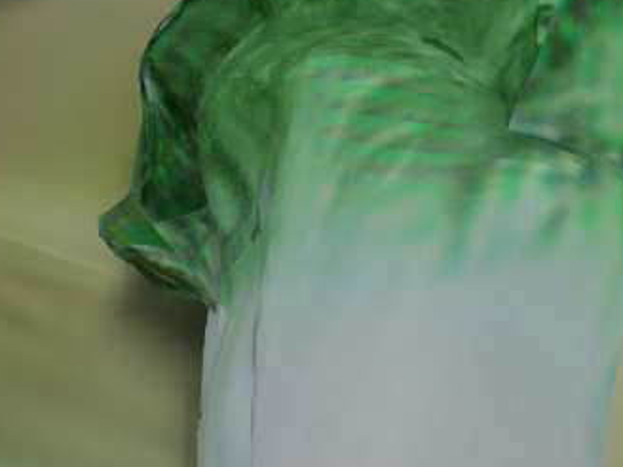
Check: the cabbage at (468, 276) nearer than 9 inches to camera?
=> yes
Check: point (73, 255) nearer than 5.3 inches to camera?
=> no
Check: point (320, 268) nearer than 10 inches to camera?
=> yes
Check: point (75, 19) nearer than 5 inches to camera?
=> no
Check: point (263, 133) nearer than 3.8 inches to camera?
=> no
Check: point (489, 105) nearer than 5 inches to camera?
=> no
